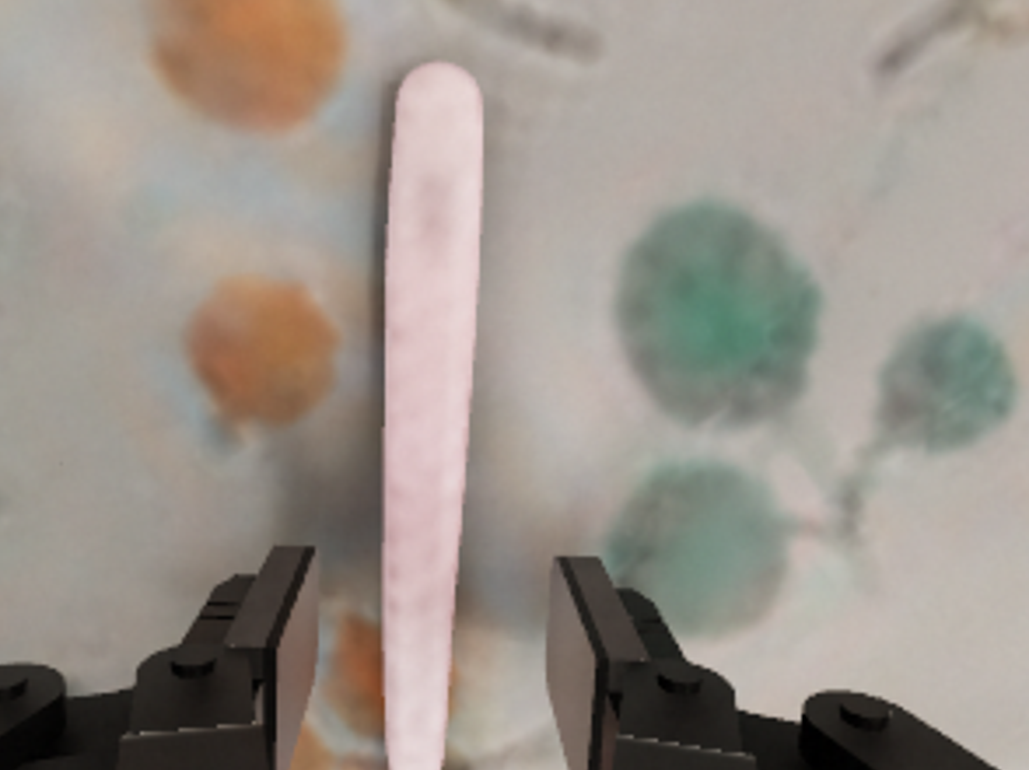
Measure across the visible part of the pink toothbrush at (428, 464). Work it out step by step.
Real span ~ 1.2 cm
Edges: (385, 463), (464, 466)
Span in pixels = sqrt((464 - 385)**2 + (466 - 463)**2) = 79 px
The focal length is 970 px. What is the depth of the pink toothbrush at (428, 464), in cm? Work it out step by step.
Distance = focal length * real span / span in pixels = 970 * 1.2 / 79 = 14.7 cm
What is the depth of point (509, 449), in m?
0.16
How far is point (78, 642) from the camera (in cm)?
16.1
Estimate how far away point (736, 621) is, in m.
0.16
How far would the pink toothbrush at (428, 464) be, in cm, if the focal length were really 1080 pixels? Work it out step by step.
Distance = focal length * real span / span in pixels = 1080 * 1.2 / 79 = 16.4 cm
